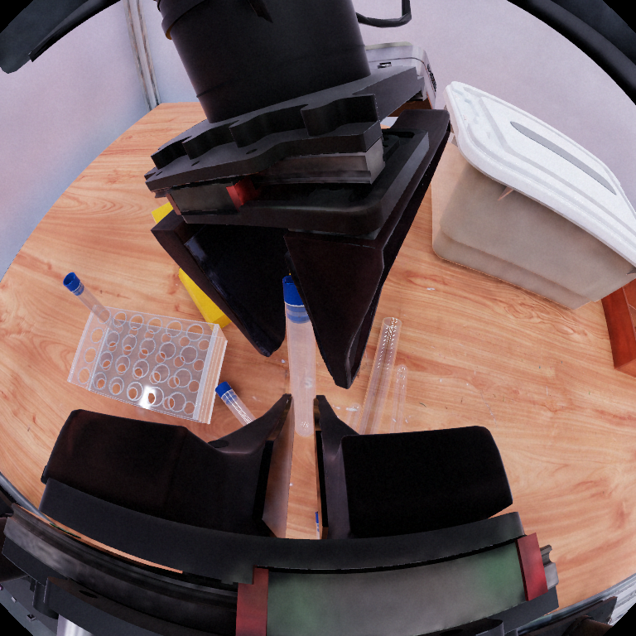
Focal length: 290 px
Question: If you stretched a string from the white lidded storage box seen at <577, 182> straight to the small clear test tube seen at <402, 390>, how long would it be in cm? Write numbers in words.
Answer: twenty-six centimetres

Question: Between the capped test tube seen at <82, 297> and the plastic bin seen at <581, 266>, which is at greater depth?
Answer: the plastic bin

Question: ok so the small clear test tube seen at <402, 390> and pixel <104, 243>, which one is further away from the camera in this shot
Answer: pixel <104, 243>

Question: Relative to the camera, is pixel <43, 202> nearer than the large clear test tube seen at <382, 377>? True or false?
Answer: false

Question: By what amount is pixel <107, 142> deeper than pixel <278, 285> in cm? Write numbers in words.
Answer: thirty centimetres

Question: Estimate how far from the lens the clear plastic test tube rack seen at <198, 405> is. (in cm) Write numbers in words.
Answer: nineteen centimetres

